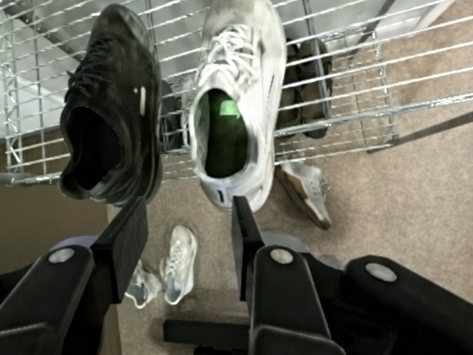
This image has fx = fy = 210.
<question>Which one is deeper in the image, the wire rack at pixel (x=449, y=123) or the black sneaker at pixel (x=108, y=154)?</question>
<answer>the wire rack</answer>
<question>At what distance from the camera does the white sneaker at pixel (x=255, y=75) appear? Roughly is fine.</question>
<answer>around 9 inches</answer>
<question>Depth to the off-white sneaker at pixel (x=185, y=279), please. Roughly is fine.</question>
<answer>around 32 inches</answer>
